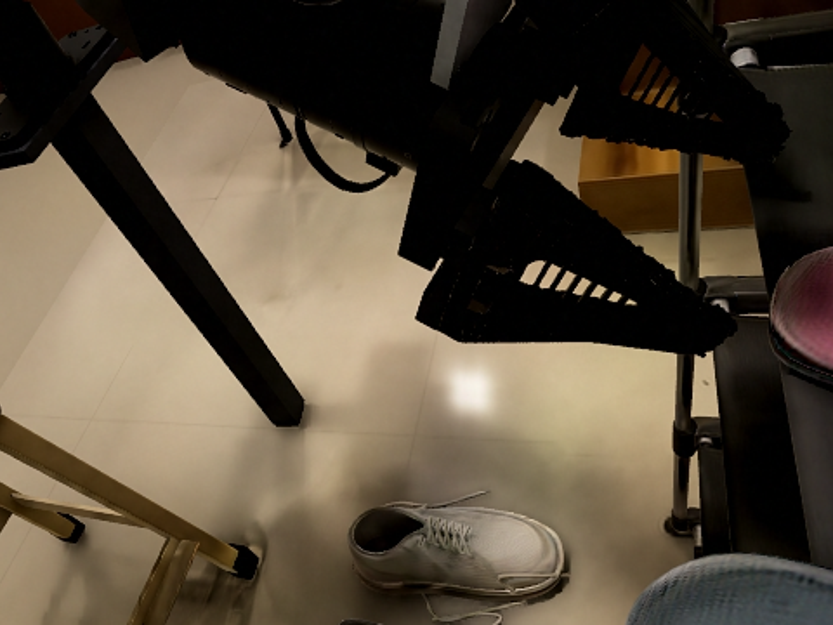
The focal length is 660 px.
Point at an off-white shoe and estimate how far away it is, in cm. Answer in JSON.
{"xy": [384, 537], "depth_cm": 80.7}
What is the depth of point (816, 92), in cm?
28.7
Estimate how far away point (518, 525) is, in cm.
72.2
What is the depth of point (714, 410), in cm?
79.2
